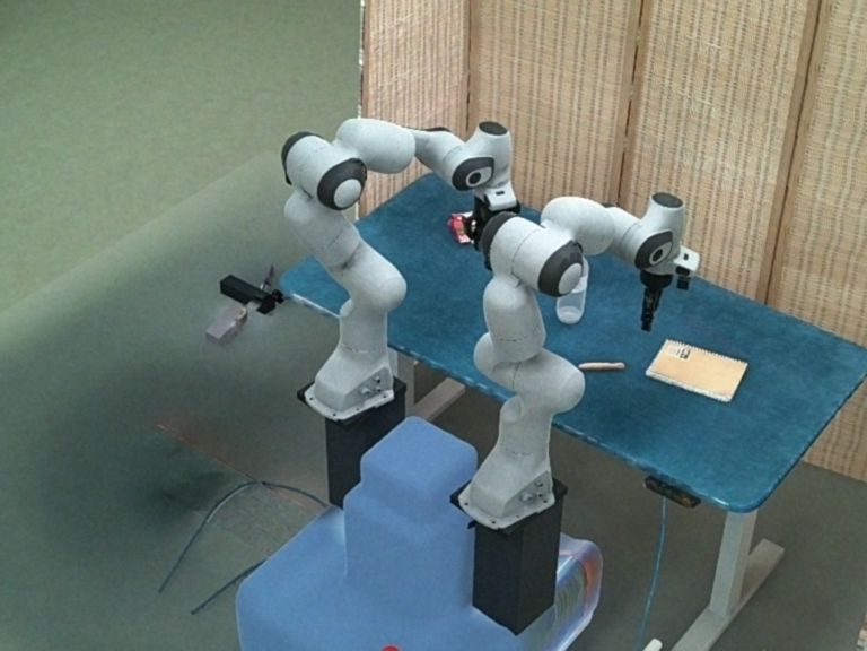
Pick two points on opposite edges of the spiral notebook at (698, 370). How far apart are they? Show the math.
Real size ≈ 21.3 cm
Opposite edges: (656, 356), (738, 383)
Size in pixels = √((738 − 656)² + (383 − 356)²) = 86 px
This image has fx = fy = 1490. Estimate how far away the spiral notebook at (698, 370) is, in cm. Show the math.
Distance = focal length × real size ÷ size in pixels = 1490 × 21.3 ÷ 86 = 369.0 cm
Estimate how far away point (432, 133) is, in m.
3.41
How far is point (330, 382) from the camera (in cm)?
349.6
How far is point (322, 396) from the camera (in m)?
3.52
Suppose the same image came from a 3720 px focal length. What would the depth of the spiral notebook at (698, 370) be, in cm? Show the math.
Distance = focal length × real size ÷ size in pixels = 3720 × 21.3 ÷ 86 = 921.3 cm
